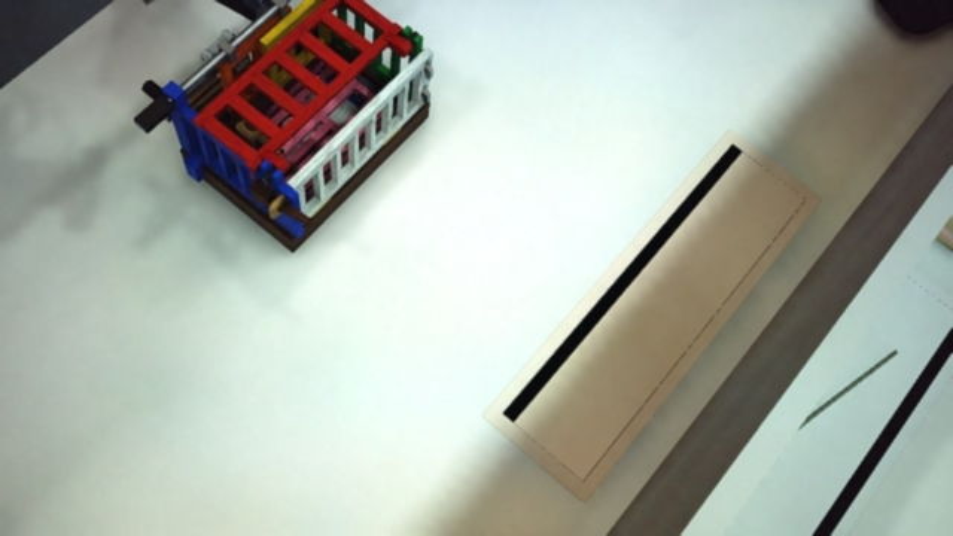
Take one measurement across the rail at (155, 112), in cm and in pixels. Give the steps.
Real span ≈ 3.4 cm
Edges: (140, 126), (171, 99)
Apparent span = √((171 - 140)² + (126 - 99)²) = 41 px
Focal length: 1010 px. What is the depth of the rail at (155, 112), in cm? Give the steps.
Depth = focal length × real span / apparent span = 1010 × 3.4 / 41 = 83.8 cm
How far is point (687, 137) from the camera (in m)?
1.035
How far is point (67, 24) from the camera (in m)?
1.447
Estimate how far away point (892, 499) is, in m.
0.919
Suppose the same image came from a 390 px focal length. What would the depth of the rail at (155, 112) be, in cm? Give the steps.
Depth = focal length × real span / apparent span = 390 × 3.4 / 41 = 32.3 cm
